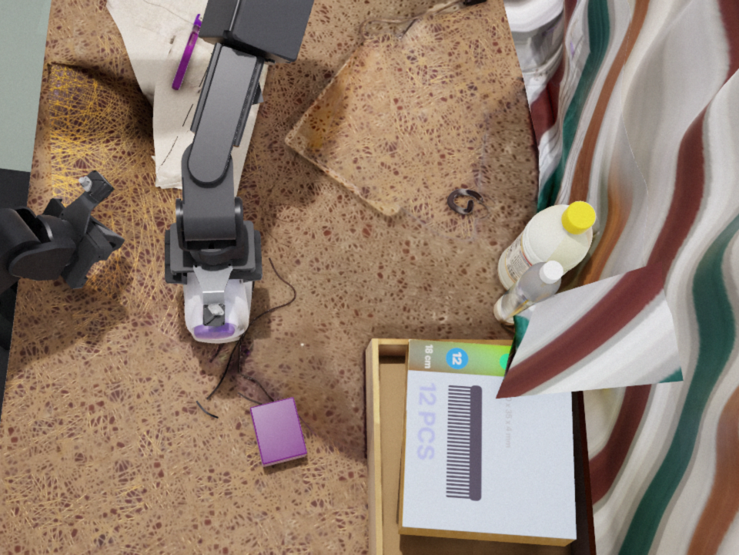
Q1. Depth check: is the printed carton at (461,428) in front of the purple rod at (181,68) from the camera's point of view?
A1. yes

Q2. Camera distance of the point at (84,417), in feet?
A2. 4.2 ft

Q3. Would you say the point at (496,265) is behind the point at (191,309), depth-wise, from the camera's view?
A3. yes

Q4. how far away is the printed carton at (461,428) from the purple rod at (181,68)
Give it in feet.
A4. 2.3 ft

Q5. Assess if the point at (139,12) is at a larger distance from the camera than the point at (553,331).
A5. yes

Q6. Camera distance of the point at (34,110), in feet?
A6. 7.1 ft

